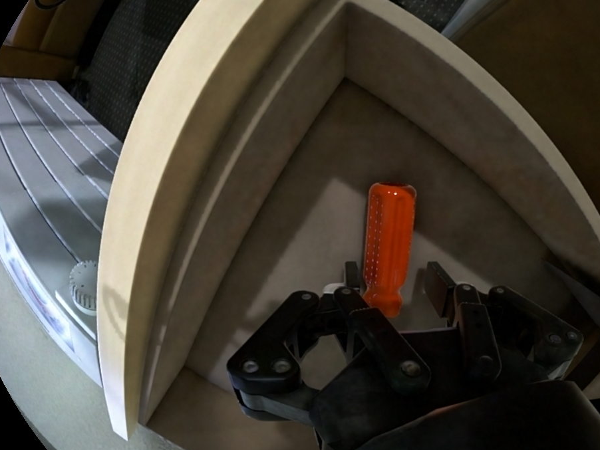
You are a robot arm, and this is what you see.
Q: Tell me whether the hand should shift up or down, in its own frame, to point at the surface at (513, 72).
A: up
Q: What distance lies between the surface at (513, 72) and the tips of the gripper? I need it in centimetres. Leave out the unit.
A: 21.7
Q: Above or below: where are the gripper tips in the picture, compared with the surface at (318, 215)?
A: below
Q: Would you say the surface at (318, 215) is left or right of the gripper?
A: left
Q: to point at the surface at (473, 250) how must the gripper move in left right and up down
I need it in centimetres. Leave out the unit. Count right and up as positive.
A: 6.8, 0.8
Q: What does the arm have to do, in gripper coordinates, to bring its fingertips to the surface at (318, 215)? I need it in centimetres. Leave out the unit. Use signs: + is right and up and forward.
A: -4.8, 3.6, 1.3
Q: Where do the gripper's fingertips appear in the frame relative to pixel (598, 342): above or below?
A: above
